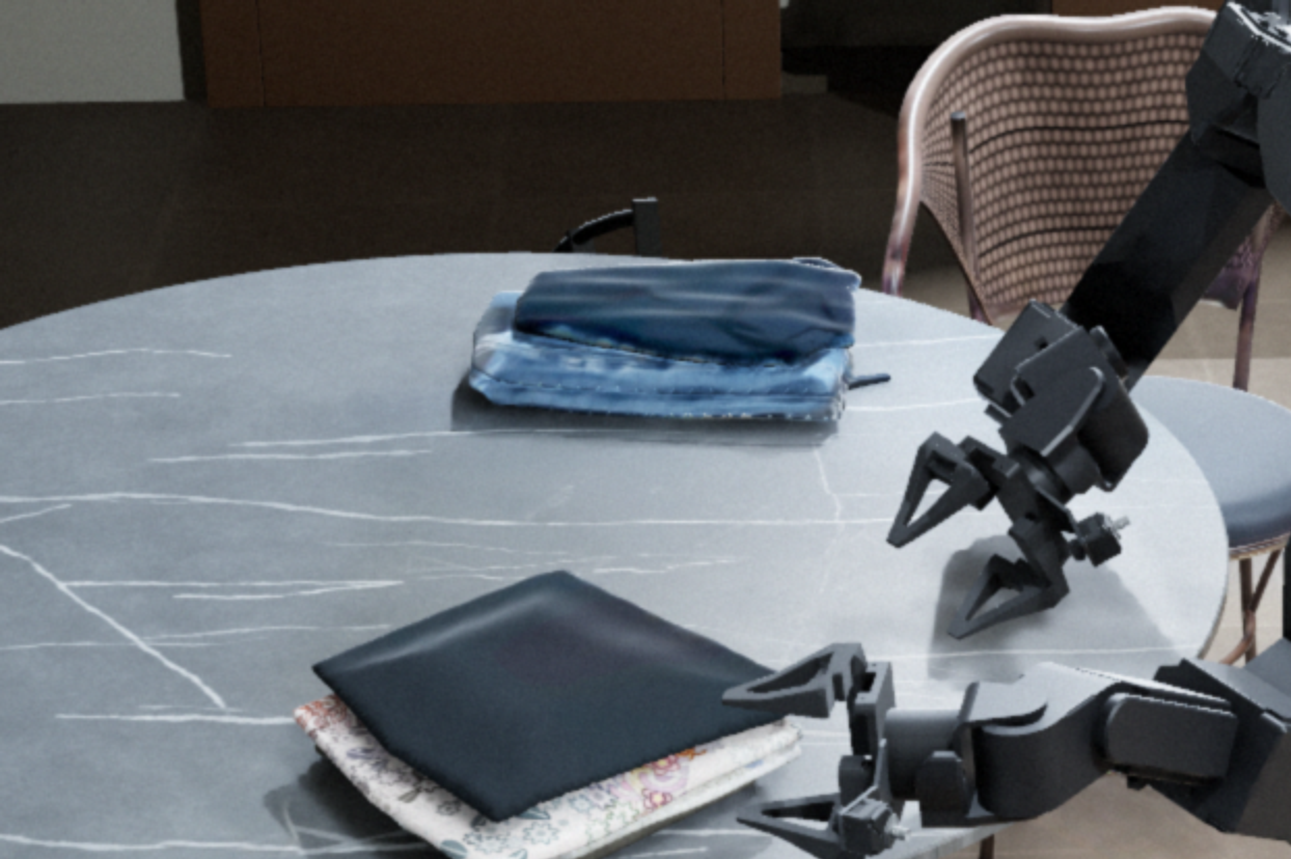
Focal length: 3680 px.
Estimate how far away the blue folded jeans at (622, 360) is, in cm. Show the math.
Actual span ~ 32.8 cm
Edge pixels: (473, 343), (840, 387)
Span in the image = sqrt((840 - 473)**2 + (387 - 343)**2) = 370 px
Distance = focal length * actual span / span in the image = 3680 * 32.8 / 370 = 326.2 cm
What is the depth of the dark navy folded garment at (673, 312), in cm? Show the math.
Actual span ~ 30.3 cm
Edge pixels: (514, 312), (857, 312)
Span in the image = 857 - 514 = 343 px
Distance = focal length * actual span / span in the image = 3680 * 30.3 / 343 = 325.1 cm
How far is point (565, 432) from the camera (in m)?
3.19
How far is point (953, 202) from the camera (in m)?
4.06
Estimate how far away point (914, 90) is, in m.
4.03
